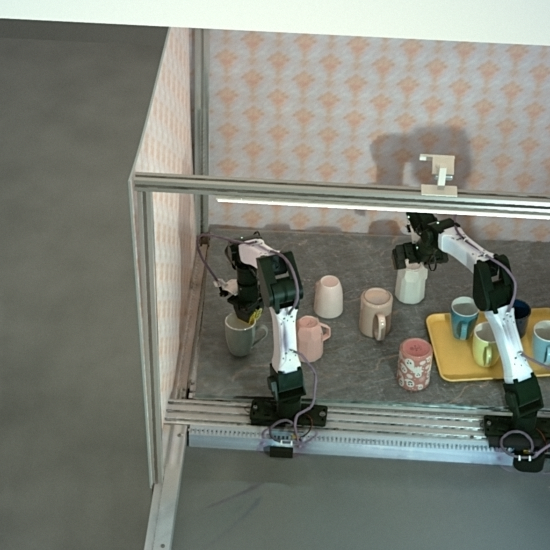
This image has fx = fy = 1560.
The segment joining the spot at x=198, y=189 and the teal blue mug at pixel x=467, y=323 has a length of 1.2 m.
A straight line from the spot at x=254, y=371 to the beige pink mug at pixel x=376, y=302 would be 0.4 m long.
The distance of the grey mug at pixel x=237, y=345 from the spot at x=249, y=138 is about 0.6 m.
Relative to the camera, the grey mug at pixel x=237, y=345 sits at a depth of 4.2 m.
The beige pink mug at pixel x=376, y=302 sits 4.3 m from the camera.
